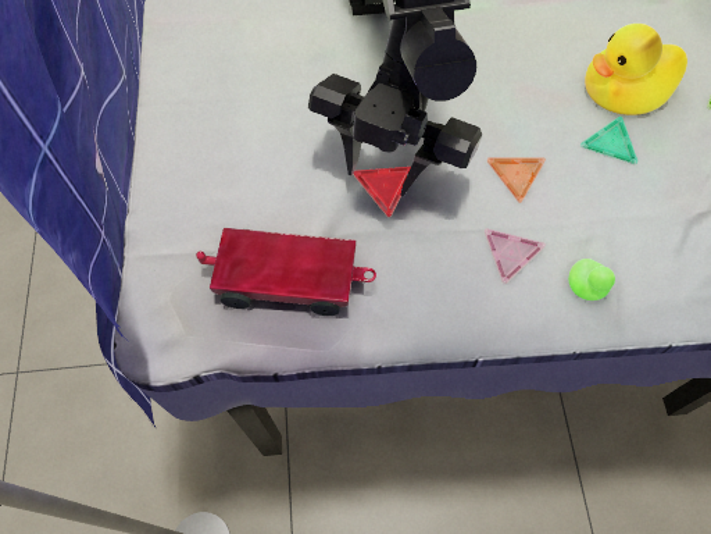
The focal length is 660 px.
(1) Give me the range from the camera to the teal green triangle tile at (x=604, y=138).
Solution: It's about 834 mm away.
(2) Please tell me the depth of the spot at (x=264, y=420) as seen from the camera.
Solution: Estimated at 1170 mm.
(3) So how far away from us is the red toy cart at (x=274, y=256) in this picture?
Solution: Roughly 731 mm from the viewpoint.
(4) How far away from the viewer does the pink triangle tile at (x=518, y=255) sit?
Solution: Depth: 765 mm.
(5) In this image, is the red triangle tile at (x=385, y=196) over 1500 mm away from the camera? True or false?
Solution: false
(6) Along the viewing direction, how far away is the orange triangle tile at (x=527, y=171)?
Solution: It's roughly 815 mm from the lens.
(7) Distance, the red toy cart at (x=274, y=256) to the pink triangle tile at (x=518, y=255)?
Solution: Around 281 mm.
(8) farther from camera: the yellow rubber duck at (x=629, y=85) or the spot at (x=143, y=533)?
Solution: It's the spot at (x=143, y=533).
